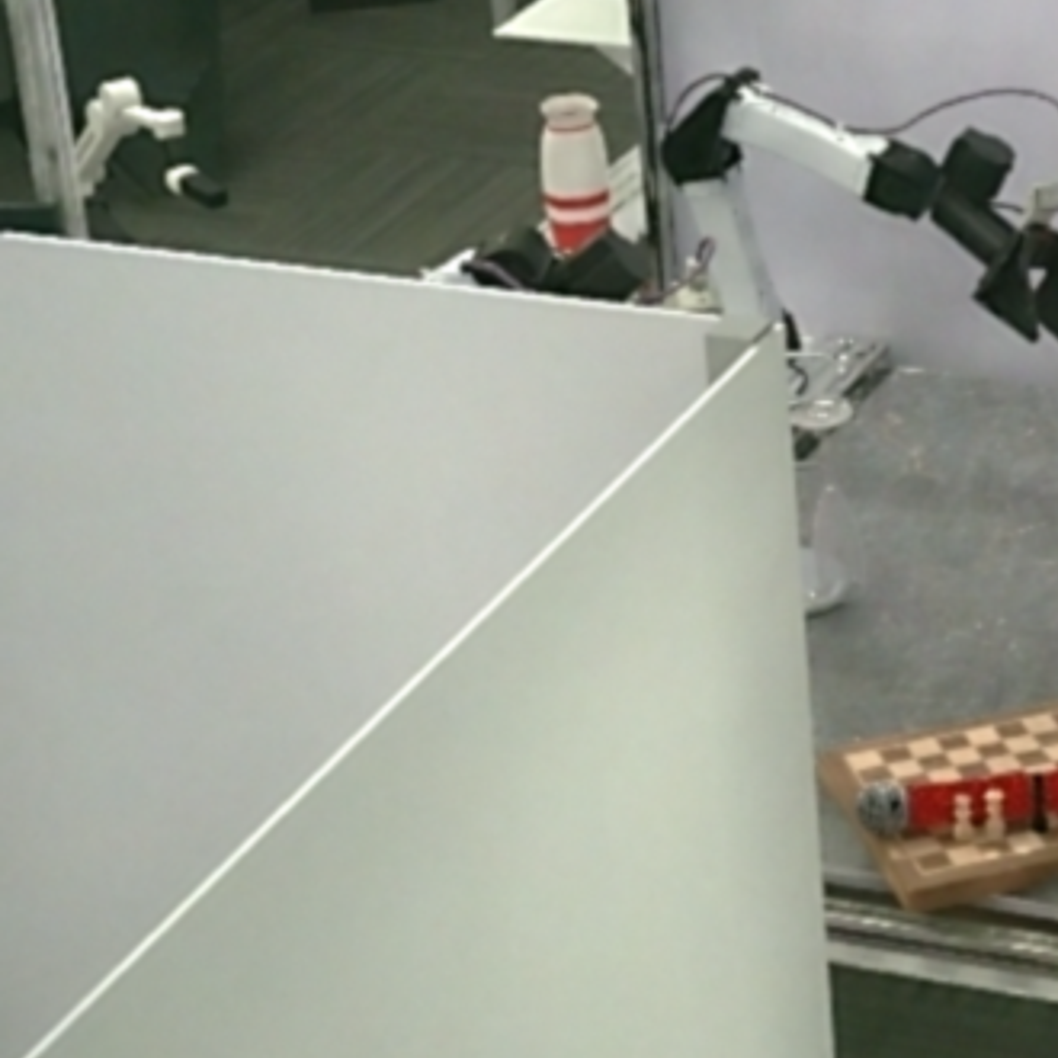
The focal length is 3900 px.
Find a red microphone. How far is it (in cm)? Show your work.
Pixel: (934, 806)
Endpoints: (856, 811), (1028, 798)
Apparent span = sqrt((1028 - 856)**2 + (811 - 798)**2) = 172 px
True span ~ 16.6 cm
Depth = focal length * true span / apparent span = 3900 * 16.6 / 172 = 376.4 cm
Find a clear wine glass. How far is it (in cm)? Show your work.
Pixel: (841, 575)
Endpoints: (821, 401), (838, 602)
Apparent span = sqrt((838 - 821)**2 + (602 - 401)**2) = 202 px
True span ~ 22.0 cm
Depth = focal length * true span / apparent span = 3900 * 22.0 / 202 = 424.8 cm
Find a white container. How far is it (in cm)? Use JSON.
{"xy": [565, 187], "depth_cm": 507.6}
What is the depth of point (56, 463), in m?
2.839
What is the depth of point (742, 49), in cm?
475.5
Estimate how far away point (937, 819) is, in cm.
372.9
